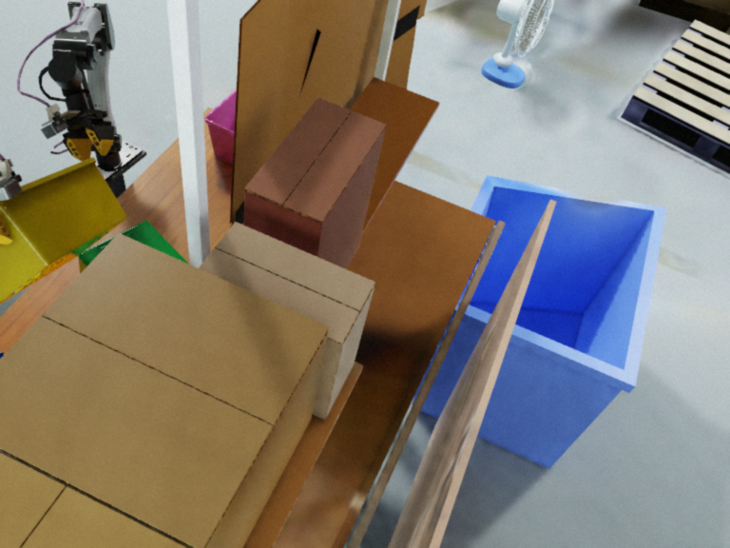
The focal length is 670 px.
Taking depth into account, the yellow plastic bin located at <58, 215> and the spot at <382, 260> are 0.84 m apart.
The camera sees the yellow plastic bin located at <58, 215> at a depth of 1.29 m.
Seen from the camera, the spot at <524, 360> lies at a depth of 2.13 m.
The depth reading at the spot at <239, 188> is 1.26 m.
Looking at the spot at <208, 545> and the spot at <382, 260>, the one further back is the spot at <382, 260>.
